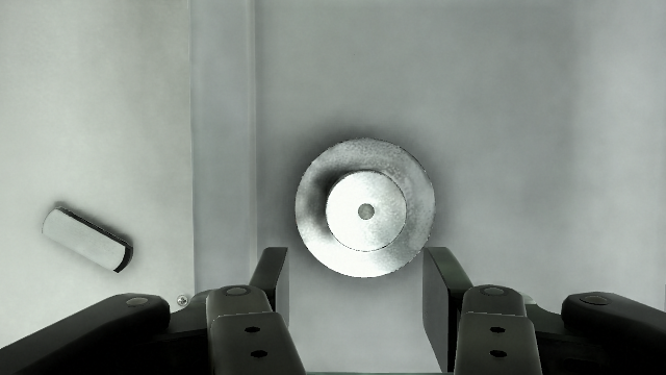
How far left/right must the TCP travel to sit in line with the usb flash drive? Approximately 14.7 cm to the left.
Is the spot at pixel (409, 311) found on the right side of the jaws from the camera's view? Yes.
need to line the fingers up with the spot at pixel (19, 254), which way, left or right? Confirmed: left.
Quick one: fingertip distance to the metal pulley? I estimate 2.8 cm.
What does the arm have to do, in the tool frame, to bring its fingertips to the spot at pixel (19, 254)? Using the gripper's own axes, the move from the fingertips to the spot at pixel (19, 254) is 19.8 cm to the left, 5.2 cm down and 20.9 cm forward.
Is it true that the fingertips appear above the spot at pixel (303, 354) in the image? Yes.
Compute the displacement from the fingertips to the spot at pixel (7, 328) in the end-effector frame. To get to the spot at pixel (7, 328): 20.8 cm to the left, 9.8 cm down and 20.7 cm forward.
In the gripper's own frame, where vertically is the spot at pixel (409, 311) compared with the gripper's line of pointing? Nudge it 2.2 cm down.
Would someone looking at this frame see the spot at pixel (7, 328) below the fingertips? Yes.
